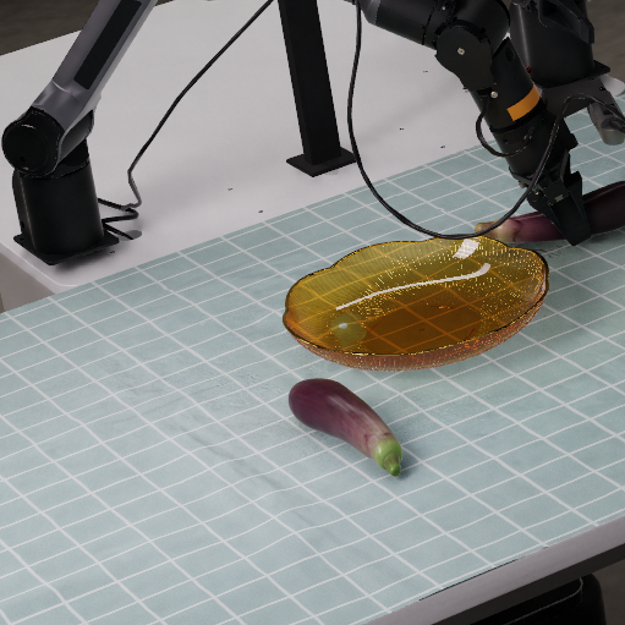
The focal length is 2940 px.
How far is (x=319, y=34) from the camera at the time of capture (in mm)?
3054

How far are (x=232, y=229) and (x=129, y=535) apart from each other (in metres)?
0.62

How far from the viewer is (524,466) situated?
243.5 cm

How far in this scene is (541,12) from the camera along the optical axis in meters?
3.04

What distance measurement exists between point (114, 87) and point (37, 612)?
120.1cm

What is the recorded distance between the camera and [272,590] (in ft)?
7.59

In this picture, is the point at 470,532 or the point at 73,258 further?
the point at 73,258

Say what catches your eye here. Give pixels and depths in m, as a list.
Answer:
- amber yellow plate (418, 302): 2.749 m
- purple eggplant (604, 218): 2.809 m

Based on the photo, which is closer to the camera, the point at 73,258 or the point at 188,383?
the point at 188,383

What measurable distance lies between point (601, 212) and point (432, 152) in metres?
0.33

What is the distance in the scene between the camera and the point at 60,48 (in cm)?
358.8

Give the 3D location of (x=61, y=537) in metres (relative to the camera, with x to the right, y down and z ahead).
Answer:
(-0.209, 0.187, 2.449)

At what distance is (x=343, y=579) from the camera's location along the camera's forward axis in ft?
7.59

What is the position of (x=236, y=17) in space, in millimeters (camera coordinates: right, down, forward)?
(-92, -359, 3589)

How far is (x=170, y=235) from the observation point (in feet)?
9.86

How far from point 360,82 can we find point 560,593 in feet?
2.13

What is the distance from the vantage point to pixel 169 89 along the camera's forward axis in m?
3.40

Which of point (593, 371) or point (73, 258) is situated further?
point (73, 258)
